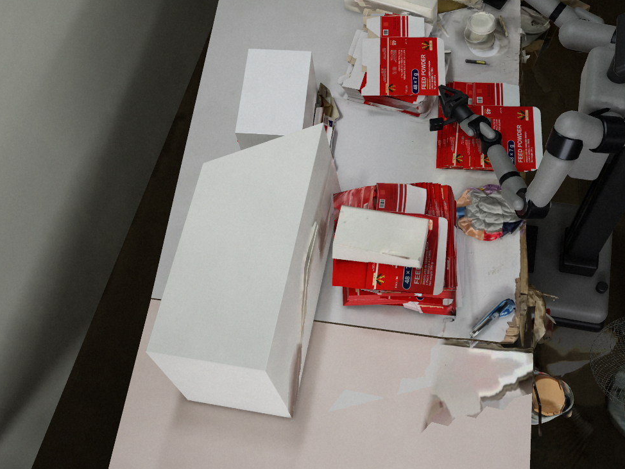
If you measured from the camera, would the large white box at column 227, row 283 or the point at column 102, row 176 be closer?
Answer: large white box at column 227, row 283
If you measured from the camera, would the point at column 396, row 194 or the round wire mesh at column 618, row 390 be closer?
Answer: point at column 396, row 194
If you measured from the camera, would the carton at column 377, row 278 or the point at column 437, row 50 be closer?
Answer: carton at column 377, row 278
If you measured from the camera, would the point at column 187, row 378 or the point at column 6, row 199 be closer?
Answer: point at column 187, row 378
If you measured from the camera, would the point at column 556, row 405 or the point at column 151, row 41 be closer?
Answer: point at column 556, row 405
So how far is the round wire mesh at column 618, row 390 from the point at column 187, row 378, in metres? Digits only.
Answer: 1.73
